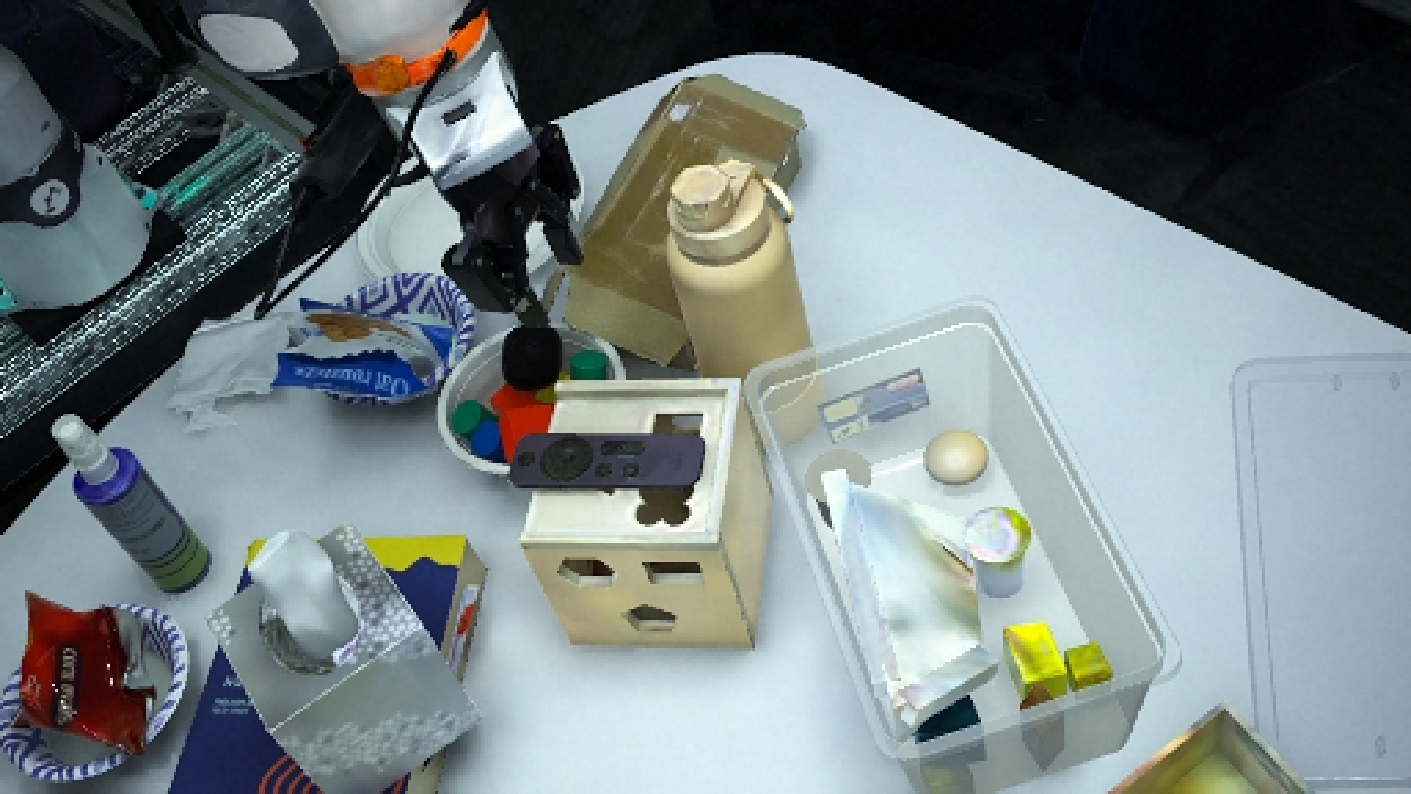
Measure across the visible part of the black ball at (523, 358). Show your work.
Actual size ≈ 4.8 cm
Endpoints: (501, 358), (561, 358)
Apparent size = 561 - 501 = 60 px
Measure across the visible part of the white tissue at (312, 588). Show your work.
Actual size ≈ 4.2 cm
Endpoints: (278, 614), (335, 572)
Apparent size = sqrt((335 - 278)^2 + (614 - 572)^2) = 71 px
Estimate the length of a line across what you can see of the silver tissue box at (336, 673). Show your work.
Actual size ≈ 11.2 cm
Endpoints: (264, 722), (418, 620)
Apparent size = sqrt((418 - 264)^2 + (722 - 620)^2) = 185 px
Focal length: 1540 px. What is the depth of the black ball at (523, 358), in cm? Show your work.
Distance from the camera = focal length * actual size / apparent size = 1540 * 4.8 / 60 = 123.2 cm
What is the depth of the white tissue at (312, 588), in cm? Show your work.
Distance from the camera = focal length * actual size / apparent size = 1540 * 4.2 / 71 = 91.1 cm
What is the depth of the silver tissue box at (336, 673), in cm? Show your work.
Distance from the camera = focal length * actual size / apparent size = 1540 * 11.2 / 185 = 93.2 cm
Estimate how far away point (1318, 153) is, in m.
2.36
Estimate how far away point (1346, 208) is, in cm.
228.2
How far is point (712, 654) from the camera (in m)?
1.13
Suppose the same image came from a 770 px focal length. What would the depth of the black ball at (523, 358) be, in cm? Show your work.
Distance from the camera = focal length * actual size / apparent size = 770 * 4.8 / 60 = 61.6 cm
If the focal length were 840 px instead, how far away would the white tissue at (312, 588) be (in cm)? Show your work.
Distance from the camera = focal length * actual size / apparent size = 840 * 4.2 / 71 = 49.7 cm
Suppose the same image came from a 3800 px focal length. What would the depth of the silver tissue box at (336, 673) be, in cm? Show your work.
Distance from the camera = focal length * actual size / apparent size = 3800 * 11.2 / 185 = 230.1 cm
